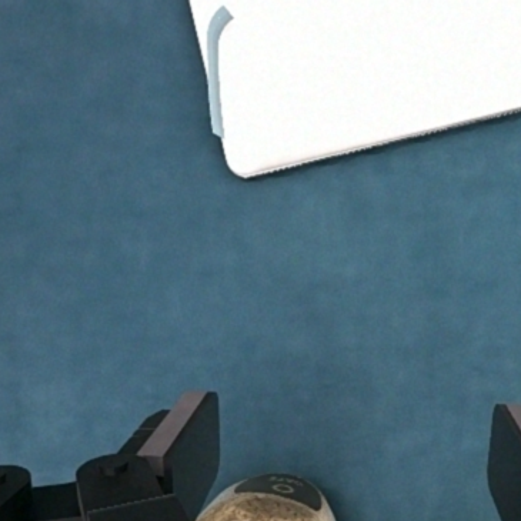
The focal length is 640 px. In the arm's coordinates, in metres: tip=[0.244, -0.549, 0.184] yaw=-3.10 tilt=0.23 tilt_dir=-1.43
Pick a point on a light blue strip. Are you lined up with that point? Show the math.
Light blue strip: at (211, 32)
Going straight down, the gripper lands at: (364, 358)
Offset right in the image ≈ -0.090 m
Offset up in the image ≈ 0.176 m
Image right, in the arm's axes = (cos(yaw), sin(yaw)) = (cos(-3.10), sin(-3.10)) = (-0.999, -0.042)
Image up, in the arm's axes = (-sin(yaw), cos(yaw)) = (0.042, -0.999)
Move = offset right × image right + offset up × image up = -0.090 × (-0.999, -0.042) + 0.176 × (0.042, -0.999) = (0.097, -0.172) m
Target = tip + move = (0.244, -0.549) + (0.097, -0.172) = (0.341, -0.721) m
Distance to move = √(0.097² + (-0.172)²) = 0.197 m
Lined up (within 0.02 m)? 0.197 ≥ 0.02, so no
